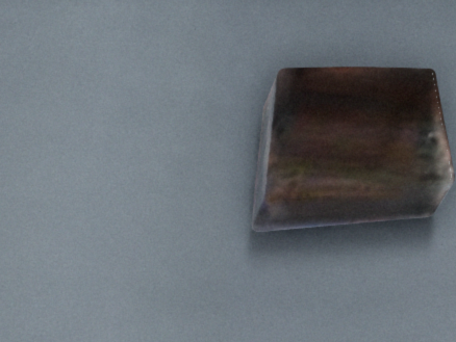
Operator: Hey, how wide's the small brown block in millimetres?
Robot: Probably around 52 mm.
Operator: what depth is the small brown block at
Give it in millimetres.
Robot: It's roughly 368 mm from the lens.
